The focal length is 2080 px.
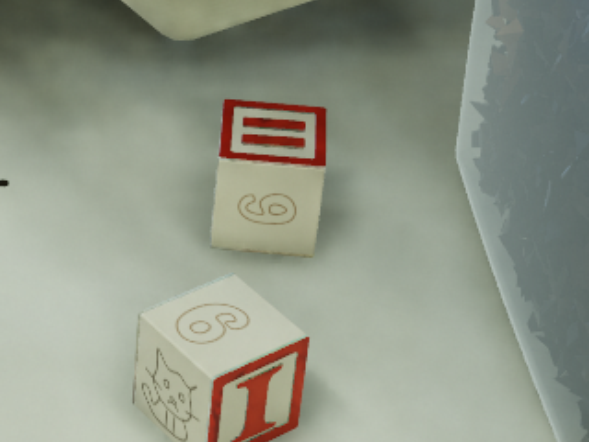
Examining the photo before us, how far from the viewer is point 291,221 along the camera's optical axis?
56.4 centimetres

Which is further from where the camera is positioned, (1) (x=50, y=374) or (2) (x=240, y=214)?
(2) (x=240, y=214)

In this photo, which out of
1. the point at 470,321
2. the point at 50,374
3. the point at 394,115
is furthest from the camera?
the point at 394,115

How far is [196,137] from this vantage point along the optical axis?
61.4 centimetres

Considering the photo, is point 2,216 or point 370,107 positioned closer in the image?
point 2,216

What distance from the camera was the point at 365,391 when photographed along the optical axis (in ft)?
1.73

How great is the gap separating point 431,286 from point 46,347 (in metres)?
0.11

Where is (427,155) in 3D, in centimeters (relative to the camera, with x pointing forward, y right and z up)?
(61.8, 4.0, 1.9)

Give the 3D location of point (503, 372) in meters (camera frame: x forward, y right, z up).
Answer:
(0.540, 0.054, -0.039)

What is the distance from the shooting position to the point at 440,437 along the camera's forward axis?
51.7 cm

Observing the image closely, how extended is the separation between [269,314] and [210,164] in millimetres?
110

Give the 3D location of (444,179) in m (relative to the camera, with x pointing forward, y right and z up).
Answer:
(0.609, 0.044, 0.012)

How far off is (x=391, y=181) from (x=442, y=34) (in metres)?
0.09

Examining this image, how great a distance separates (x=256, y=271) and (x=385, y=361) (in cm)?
4.8

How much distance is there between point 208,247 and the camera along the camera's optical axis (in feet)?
1.87

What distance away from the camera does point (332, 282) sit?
1.849 feet

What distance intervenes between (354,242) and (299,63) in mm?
93

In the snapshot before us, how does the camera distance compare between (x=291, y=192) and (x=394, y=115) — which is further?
(x=394, y=115)

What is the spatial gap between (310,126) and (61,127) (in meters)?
0.08

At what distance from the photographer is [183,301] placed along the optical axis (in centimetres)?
50.3

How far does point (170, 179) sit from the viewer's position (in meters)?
0.59

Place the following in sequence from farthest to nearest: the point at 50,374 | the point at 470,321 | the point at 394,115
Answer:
the point at 394,115, the point at 470,321, the point at 50,374

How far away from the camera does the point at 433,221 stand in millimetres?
591
